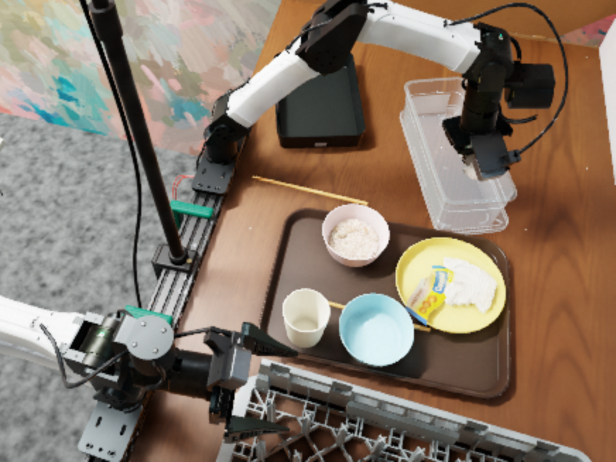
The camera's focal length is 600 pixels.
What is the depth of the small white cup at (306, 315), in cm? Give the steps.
True size ≈ 9.6 cm
Edges: (306, 288), (306, 347)
Apparent size = 347 - 288 = 59 px
Distance = focal length · true size / apparent size = 600 · 9.6 / 59 = 97.6 cm
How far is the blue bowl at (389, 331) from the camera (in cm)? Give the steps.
True size ≈ 12.0 cm
Edges: (339, 330), (413, 330)
Apparent size = 413 - 339 = 74 px
Distance = focal length · true size / apparent size = 600 · 12.0 / 74 = 97.3 cm
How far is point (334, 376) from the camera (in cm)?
96.6
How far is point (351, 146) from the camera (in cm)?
125.6
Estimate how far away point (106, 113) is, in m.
2.223
